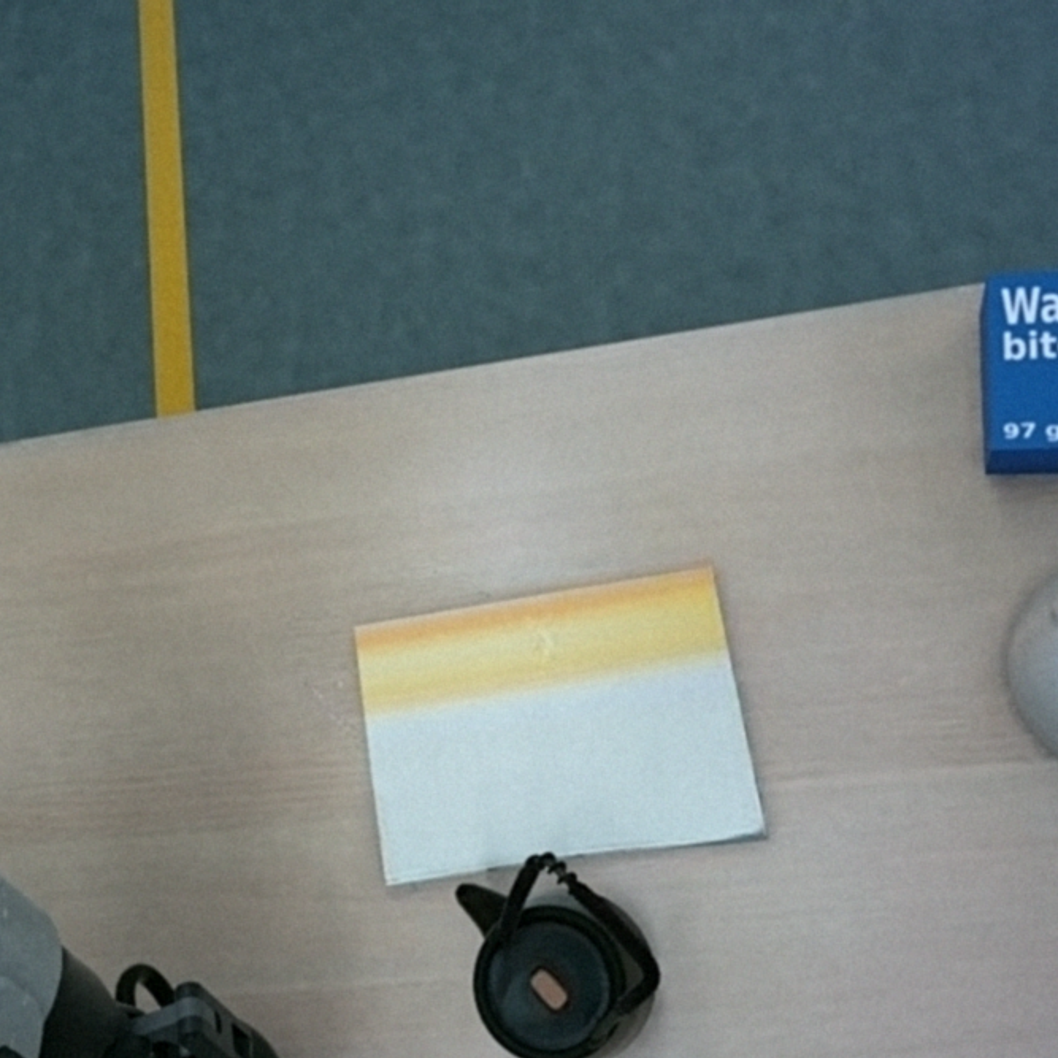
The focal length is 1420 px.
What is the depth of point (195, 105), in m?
2.034
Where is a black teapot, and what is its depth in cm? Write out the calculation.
Location: (505, 920)
Edges: (474, 997), (640, 929)
Apparent size = √((640 - 474)² + (997 - 929)²) = 179 px
Actual size ≈ 9.5 cm
Depth = focal length × actual size / apparent size = 1420 × 9.5 / 179 = 75.4 cm
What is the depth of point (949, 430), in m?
0.767
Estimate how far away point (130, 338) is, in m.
1.994
